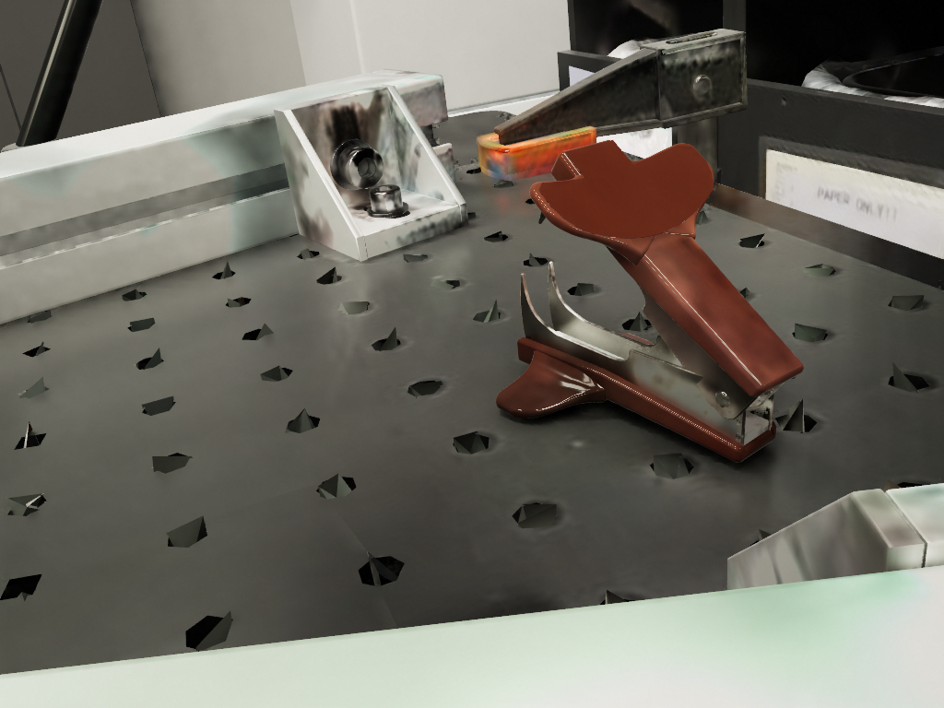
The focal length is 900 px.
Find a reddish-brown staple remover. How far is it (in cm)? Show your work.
Location: (654, 206)
Edges: (644, 417), (688, 143)
Size in the image = √((688 − 644)² + (417 − 143)²) = 278 px
Physical size ≈ 4.9 cm
Distance = focal length × physical size / size in the image = 900 × 4.9 / 278 = 15.9 cm
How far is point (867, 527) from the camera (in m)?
0.070
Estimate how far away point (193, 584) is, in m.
0.136
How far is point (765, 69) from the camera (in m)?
1.029
